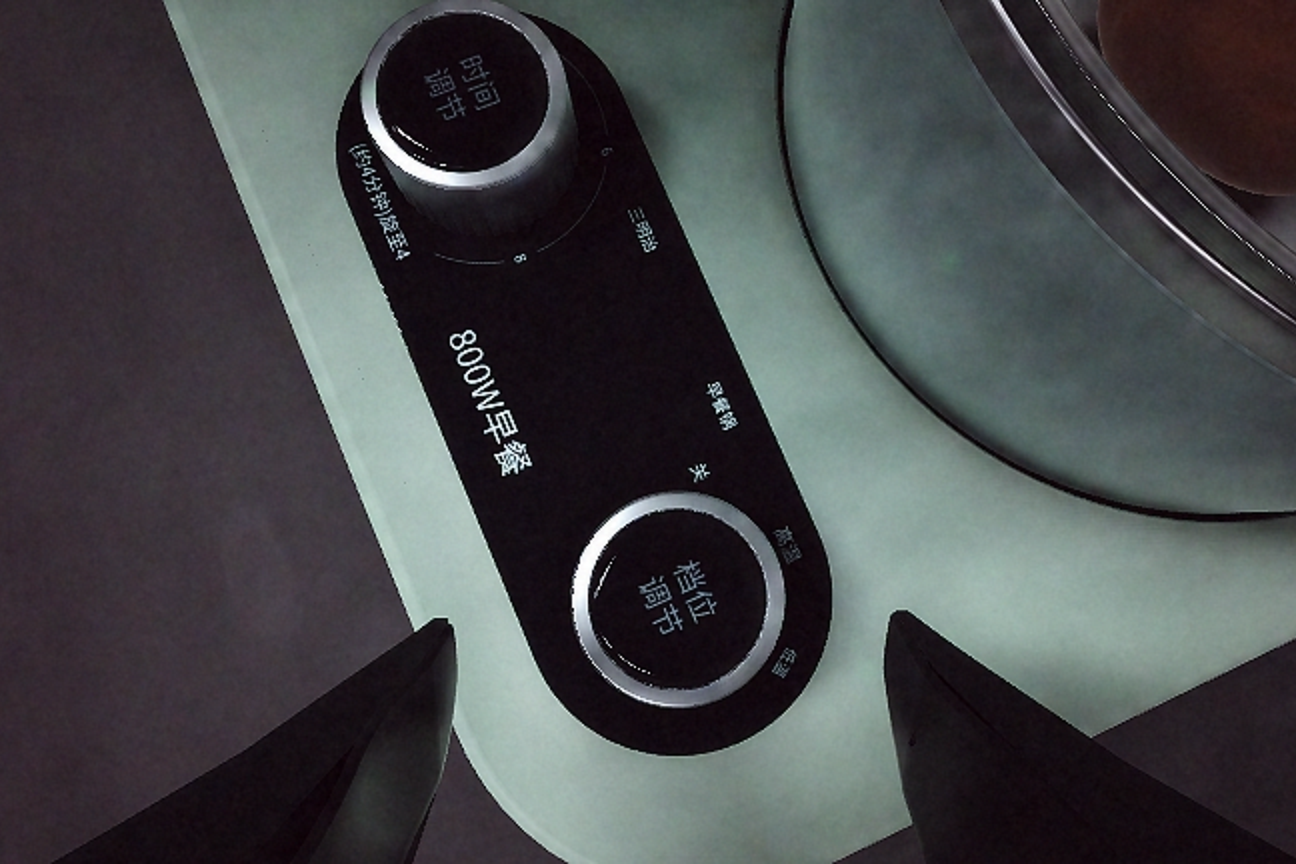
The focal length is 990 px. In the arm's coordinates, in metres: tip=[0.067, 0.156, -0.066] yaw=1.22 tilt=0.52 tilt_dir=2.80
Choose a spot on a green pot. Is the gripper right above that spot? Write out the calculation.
Green pot: at (1107, 399)
Spot straight below the gripper: (670, 646)
Error right in the picture: about 0.053 m
Error up in the picture: about 0.033 m
Picture right, in the arm's axes = (cos(yaw), sin(yaw)) = (cos(1.22), sin(1.22)) = (0.344, 0.939)
Picture up, in the arm's axes = (-sin(yaw), cos(yaw)) = (-0.939, 0.344)
Move = error right * picture right + error up * picture up = 0.053 * (0.344, 0.939) + 0.033 * (-0.939, 0.344) = (-0.013, 0.061) m
New position = tip + move = (0.067, 0.156) + (-0.013, 0.061) = (0.054, 0.217) m
Length of the move = sqrt((-0.013)^2 + 0.061^2) = 0.062 m
Lined up (within 0.02 m)? 0.062 >= 0.02, so no
